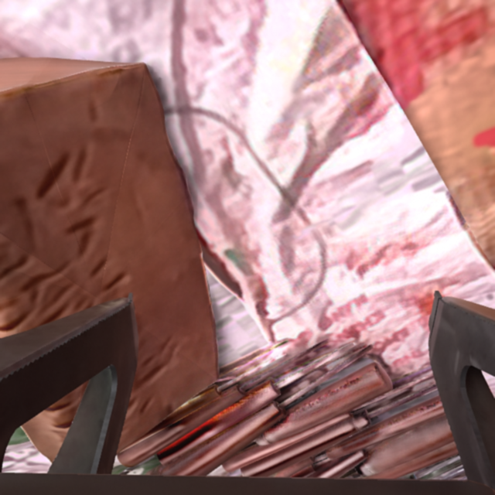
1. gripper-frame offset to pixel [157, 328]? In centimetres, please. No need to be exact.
6 centimetres to the left, then 8 centimetres down, then 13 centimetres forward.
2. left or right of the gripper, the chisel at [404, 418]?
Right.
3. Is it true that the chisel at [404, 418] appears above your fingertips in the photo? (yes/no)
No.
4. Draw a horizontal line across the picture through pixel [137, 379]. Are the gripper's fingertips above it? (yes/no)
Yes.
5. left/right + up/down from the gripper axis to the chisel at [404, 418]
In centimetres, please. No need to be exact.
10 centimetres to the right, then 19 centimetres down.
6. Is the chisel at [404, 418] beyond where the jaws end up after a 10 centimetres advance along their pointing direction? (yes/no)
Yes.
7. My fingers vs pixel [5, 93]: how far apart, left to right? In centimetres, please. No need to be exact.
9 centimetres to the left.
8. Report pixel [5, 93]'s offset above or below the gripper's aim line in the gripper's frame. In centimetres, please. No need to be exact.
4 centimetres up.
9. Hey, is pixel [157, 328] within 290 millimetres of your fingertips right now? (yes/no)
Yes.
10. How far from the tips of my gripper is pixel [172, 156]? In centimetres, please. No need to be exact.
13 centimetres.
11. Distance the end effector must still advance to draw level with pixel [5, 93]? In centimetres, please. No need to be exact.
8 centimetres.
